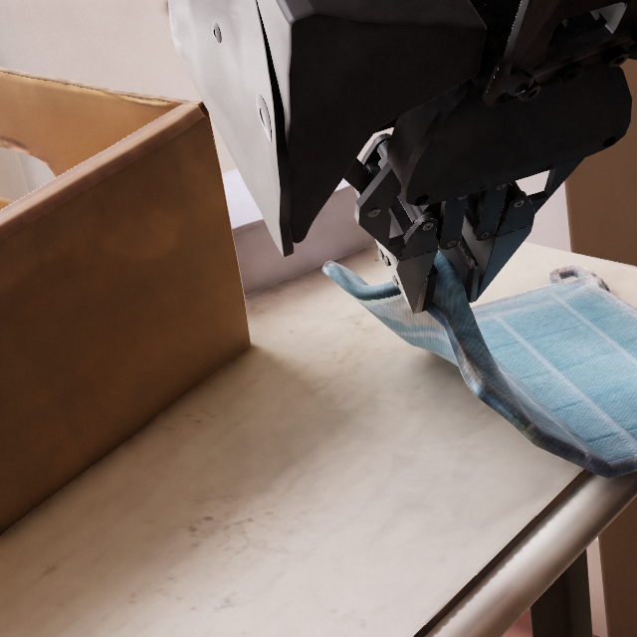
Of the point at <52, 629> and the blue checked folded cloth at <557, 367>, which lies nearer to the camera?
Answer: The point at <52, 629>
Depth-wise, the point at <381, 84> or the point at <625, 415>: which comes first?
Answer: The point at <381, 84>
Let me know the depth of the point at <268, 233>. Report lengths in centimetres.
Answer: 70.0 centimeters
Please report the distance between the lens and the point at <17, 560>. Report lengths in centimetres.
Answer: 56.5 centimeters
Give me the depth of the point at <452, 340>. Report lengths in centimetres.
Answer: 53.4 centimeters
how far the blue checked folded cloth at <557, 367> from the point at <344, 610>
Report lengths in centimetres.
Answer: 14.4 centimeters
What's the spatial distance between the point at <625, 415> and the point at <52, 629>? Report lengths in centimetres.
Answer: 21.2 centimeters
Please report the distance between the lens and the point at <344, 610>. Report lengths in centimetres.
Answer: 51.7 centimeters
